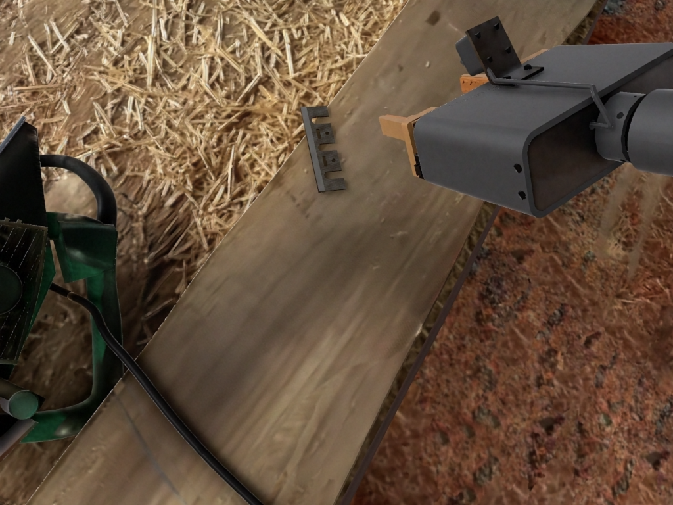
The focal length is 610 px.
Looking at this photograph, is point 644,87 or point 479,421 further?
point 479,421

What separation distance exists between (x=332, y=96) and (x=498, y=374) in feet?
3.317

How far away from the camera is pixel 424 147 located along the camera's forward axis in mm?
365

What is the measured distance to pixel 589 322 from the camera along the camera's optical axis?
154.9 centimetres

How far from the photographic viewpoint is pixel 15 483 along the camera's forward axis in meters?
0.456

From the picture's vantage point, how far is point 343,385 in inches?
18.39

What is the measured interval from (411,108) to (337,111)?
72 mm

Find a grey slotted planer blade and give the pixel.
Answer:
(334,183)

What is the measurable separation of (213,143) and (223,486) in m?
0.317

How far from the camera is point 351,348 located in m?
0.479

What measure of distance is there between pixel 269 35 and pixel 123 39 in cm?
14.8

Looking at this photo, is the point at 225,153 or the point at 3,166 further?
the point at 225,153

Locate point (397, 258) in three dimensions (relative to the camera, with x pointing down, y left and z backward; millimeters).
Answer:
(5, -51, -516)

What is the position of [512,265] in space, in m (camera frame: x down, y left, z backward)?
(0.034, -0.449, -1.563)

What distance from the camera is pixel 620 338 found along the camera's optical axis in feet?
5.085

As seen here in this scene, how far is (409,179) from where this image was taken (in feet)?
1.795

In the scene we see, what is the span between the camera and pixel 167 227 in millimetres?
549

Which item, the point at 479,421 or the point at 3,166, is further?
the point at 479,421

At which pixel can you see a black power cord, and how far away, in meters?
(250,497), 0.417 meters
